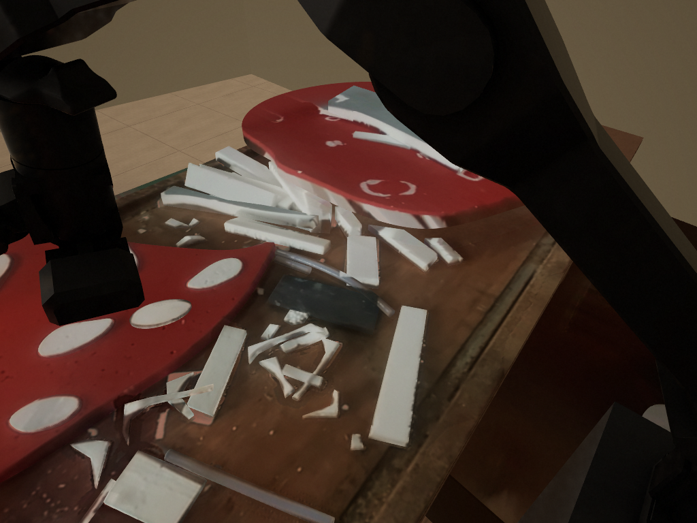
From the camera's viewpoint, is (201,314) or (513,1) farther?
(201,314)

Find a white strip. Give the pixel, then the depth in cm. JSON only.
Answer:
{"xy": [175, 194], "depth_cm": 57.0}

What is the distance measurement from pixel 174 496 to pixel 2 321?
24.2 centimetres

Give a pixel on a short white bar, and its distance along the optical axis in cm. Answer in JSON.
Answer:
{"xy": [224, 351], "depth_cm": 38.7}

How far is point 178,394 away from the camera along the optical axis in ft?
1.148

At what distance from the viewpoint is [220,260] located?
0.463 meters

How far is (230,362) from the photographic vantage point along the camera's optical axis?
0.378 meters

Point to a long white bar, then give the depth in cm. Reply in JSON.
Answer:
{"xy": [393, 430], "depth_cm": 33.5}

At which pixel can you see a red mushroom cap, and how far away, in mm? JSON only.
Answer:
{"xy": [331, 159], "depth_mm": 541}

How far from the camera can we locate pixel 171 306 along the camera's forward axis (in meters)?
0.408

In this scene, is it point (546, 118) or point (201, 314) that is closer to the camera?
point (546, 118)

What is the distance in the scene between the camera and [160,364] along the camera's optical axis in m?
0.365

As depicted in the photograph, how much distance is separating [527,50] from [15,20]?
0.241 meters

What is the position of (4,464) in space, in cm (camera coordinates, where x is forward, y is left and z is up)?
(29.7, 24.2, -14.3)

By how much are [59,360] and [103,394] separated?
0.058 meters

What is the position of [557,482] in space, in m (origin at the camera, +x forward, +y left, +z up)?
(0.427, -0.211, -0.223)

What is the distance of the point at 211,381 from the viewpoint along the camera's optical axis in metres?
0.362

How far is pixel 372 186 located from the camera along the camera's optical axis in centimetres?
49.2

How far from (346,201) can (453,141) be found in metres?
0.321

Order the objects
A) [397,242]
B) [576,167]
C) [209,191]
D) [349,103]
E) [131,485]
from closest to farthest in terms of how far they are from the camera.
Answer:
1. [576,167]
2. [131,485]
3. [397,242]
4. [209,191]
5. [349,103]

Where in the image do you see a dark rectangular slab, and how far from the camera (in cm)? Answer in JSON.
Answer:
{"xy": [341, 308], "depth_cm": 43.1}

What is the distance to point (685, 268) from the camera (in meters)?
0.173
